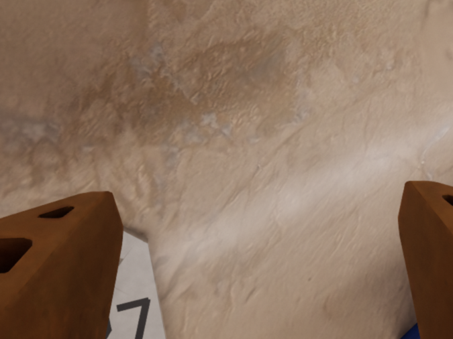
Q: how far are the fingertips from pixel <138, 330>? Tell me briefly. Pixel <138, 330> is 11.2 cm away.
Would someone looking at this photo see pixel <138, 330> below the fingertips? Yes.
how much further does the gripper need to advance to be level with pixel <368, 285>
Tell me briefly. 5.4 cm ahead.
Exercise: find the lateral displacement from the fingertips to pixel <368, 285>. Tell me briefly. Looks like 5.2 cm to the right.
